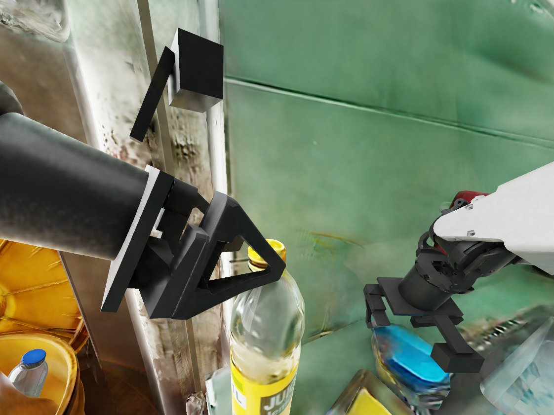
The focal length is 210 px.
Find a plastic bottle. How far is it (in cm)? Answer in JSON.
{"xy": [269, 371], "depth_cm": 19.4}
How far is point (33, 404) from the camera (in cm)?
34.2
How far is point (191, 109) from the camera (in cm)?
13.9
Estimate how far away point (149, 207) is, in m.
0.085
